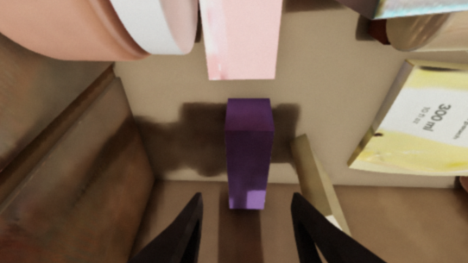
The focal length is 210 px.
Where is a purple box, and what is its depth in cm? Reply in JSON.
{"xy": [247, 168], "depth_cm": 18.7}
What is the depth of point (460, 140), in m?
0.180
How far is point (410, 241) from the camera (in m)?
0.222
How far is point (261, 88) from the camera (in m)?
0.185
